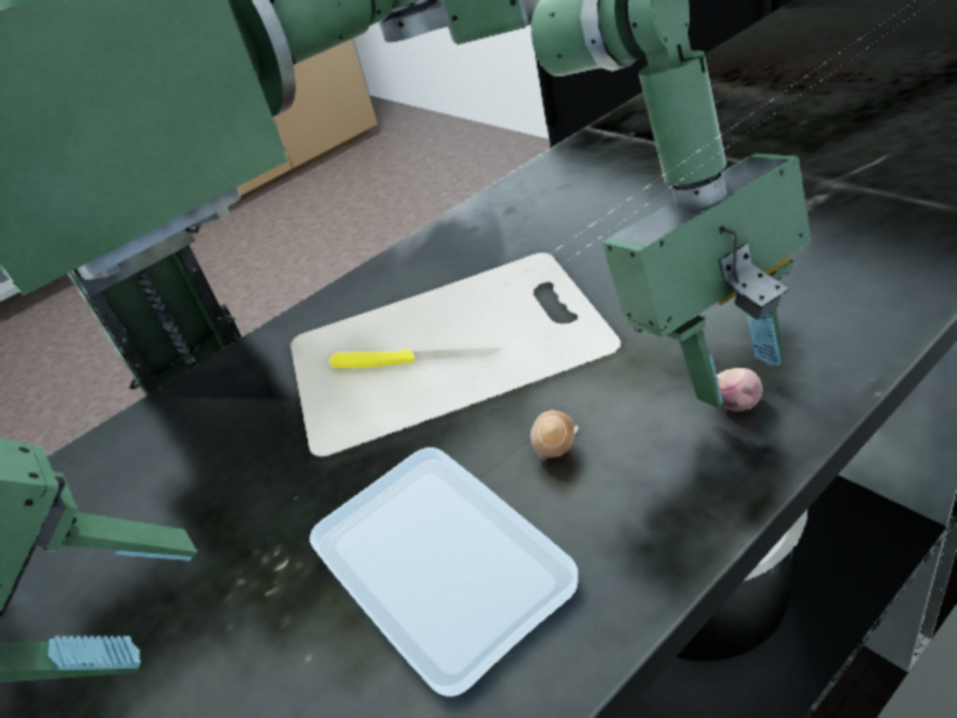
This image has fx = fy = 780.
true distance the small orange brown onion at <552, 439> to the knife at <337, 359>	276 mm
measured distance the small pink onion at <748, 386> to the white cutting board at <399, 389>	322 mm
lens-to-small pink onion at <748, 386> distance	626 mm
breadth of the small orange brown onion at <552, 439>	35 mm
